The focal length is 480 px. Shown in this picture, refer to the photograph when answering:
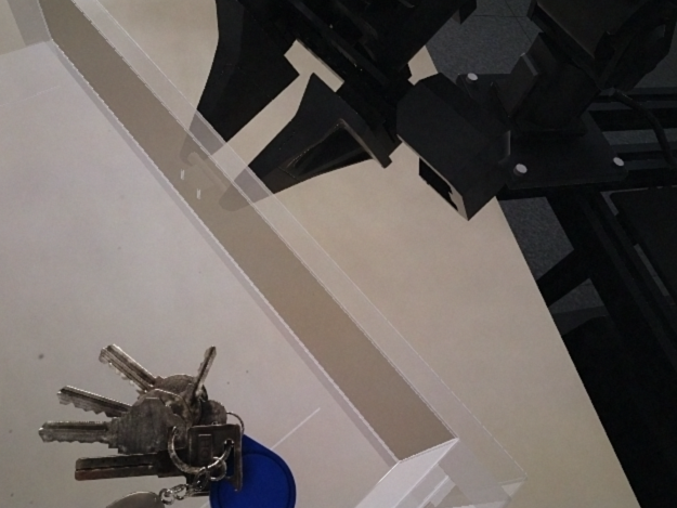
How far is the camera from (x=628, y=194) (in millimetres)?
445

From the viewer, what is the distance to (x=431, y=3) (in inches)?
7.50

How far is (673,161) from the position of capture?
0.44 m

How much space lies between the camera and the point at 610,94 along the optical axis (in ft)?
1.34

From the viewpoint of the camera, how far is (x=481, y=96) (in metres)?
0.42

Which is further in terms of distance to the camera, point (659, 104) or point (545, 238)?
point (545, 238)

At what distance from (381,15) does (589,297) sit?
1353 mm

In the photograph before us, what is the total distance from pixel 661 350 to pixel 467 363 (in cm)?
16.9

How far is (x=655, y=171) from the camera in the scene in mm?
439

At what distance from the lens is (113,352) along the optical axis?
0.630ft

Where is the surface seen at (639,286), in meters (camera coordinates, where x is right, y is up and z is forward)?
(0.249, -0.027, 0.407)

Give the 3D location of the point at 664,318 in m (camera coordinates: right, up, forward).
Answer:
(0.259, -0.052, 0.391)

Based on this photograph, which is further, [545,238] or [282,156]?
[545,238]

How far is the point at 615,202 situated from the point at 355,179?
0.796ft

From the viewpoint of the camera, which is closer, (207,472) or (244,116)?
(207,472)

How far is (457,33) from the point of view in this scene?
1.86 metres

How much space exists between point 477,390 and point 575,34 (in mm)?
240
